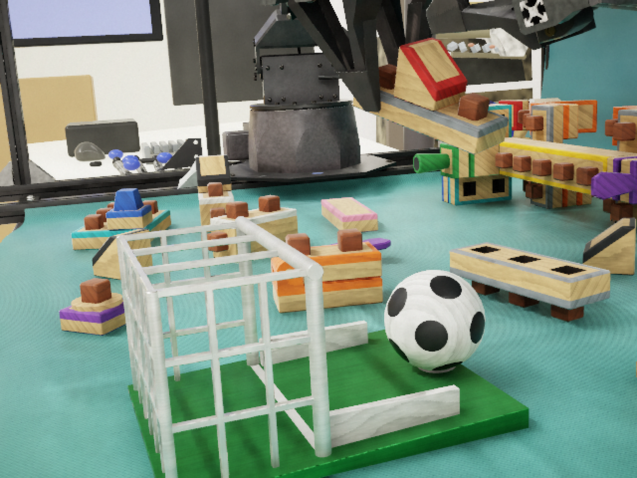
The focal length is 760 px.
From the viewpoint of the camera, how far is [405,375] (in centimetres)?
33.3

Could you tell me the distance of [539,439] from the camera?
0.287m

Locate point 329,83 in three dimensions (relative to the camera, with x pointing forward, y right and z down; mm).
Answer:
(892, 13, -182)

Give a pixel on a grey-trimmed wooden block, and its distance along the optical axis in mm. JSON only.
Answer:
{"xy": [465, 131], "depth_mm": 435}

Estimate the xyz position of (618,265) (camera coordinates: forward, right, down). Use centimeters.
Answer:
(49.0, 19.2, 1.7)

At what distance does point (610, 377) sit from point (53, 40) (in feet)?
4.243

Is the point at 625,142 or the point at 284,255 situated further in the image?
the point at 625,142

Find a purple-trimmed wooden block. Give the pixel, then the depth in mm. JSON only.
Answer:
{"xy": [91, 316], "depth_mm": 429}

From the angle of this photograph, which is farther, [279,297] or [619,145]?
[619,145]

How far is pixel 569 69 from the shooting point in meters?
1.077

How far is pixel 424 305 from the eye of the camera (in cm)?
31.7

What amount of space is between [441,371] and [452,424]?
0.161 ft

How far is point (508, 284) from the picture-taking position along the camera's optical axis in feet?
1.412

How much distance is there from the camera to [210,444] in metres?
0.288

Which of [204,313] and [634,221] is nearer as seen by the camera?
[204,313]

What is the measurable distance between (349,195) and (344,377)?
1.757ft

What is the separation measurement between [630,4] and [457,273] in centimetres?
21.2

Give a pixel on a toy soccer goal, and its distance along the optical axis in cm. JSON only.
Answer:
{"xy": [377, 410], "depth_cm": 28.1}

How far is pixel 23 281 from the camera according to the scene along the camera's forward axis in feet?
1.847

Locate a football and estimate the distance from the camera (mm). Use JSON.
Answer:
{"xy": [450, 329], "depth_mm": 315}

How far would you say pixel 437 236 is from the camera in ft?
2.077
